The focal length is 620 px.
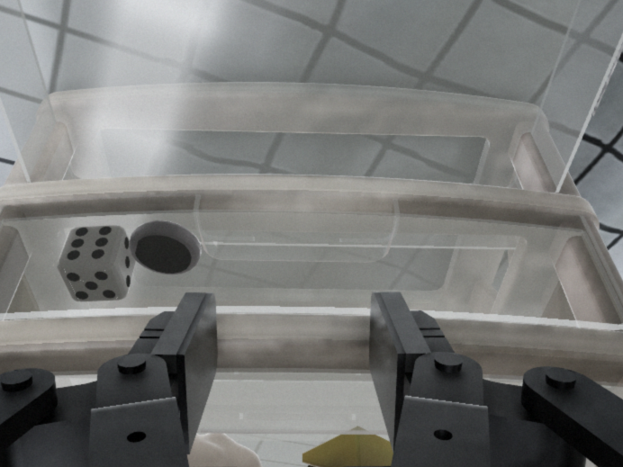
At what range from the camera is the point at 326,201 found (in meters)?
0.21

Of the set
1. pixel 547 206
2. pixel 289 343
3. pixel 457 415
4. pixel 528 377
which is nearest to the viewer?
pixel 457 415

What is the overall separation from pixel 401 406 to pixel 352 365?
0.05m

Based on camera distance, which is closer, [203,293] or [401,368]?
[401,368]

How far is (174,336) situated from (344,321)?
5.5 cm

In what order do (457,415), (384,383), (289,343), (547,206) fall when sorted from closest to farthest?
(457,415), (384,383), (289,343), (547,206)

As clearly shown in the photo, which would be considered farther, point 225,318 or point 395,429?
point 225,318

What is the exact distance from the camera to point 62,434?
10.4 centimetres

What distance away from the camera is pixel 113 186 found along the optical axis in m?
0.21

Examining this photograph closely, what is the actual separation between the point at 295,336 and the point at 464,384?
0.06 m

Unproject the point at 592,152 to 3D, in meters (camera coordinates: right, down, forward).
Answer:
(0.128, -0.037, 0.284)

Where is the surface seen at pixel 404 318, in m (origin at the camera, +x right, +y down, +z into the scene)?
(0.021, 0.019, 0.137)

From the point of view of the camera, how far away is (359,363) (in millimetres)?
169

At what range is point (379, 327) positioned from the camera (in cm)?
14.3

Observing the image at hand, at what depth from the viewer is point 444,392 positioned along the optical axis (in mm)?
104

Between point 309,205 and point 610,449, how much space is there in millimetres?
134

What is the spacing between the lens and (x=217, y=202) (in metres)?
0.21

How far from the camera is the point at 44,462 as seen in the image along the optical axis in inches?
4.11

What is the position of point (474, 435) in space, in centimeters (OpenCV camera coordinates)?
(2.2, 2.7, 8.3)

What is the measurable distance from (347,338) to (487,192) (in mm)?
83

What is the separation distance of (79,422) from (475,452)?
6.5 cm

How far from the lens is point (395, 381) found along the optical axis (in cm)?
12.2

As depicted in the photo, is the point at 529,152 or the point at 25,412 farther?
the point at 529,152
